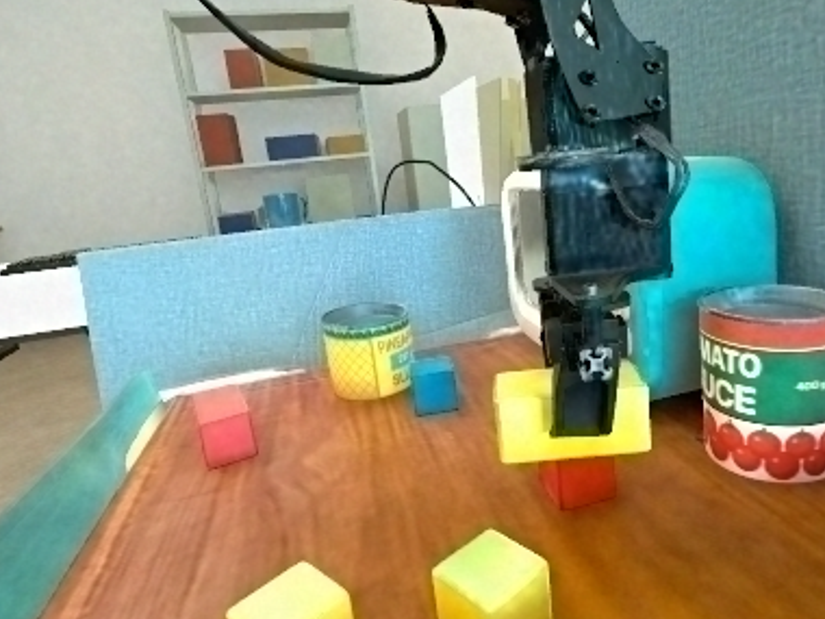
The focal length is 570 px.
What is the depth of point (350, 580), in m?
0.234
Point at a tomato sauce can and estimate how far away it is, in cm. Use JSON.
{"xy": [750, 348], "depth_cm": 26.1}
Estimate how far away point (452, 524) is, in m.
0.263
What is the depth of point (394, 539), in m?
0.257
